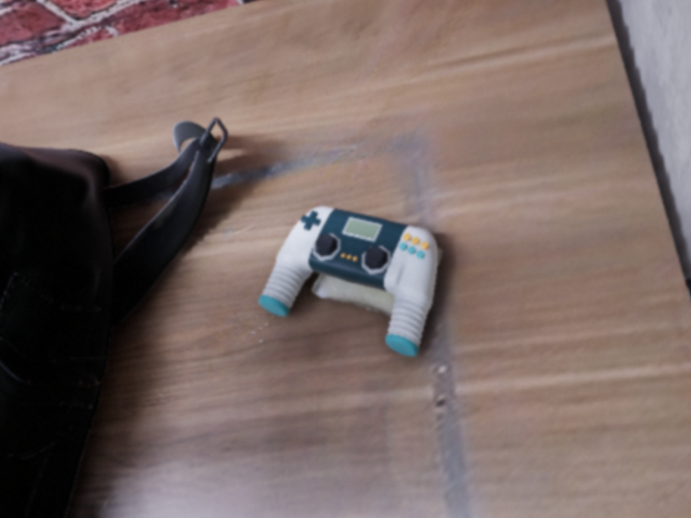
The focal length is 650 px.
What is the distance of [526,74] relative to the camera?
0.66 metres

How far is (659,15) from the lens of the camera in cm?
54.2

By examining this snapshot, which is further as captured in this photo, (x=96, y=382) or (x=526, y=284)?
(x=96, y=382)

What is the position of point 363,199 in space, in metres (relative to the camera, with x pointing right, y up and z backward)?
(0.019, 0.060, -0.655)

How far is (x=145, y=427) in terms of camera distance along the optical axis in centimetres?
61.7

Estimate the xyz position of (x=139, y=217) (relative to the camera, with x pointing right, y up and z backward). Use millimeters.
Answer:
(-229, 46, -732)

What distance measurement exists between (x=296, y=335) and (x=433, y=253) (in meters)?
0.15

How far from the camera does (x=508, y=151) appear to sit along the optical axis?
2.066 feet

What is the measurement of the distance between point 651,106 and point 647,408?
29.4 cm

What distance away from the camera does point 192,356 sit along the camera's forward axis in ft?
2.08

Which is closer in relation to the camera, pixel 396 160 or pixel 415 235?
pixel 415 235

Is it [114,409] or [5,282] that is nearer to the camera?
[5,282]

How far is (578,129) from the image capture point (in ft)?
2.03

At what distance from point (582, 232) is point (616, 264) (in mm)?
42

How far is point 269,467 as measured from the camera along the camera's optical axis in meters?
0.56

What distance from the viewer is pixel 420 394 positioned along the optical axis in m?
0.55

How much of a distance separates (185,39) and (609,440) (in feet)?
2.24
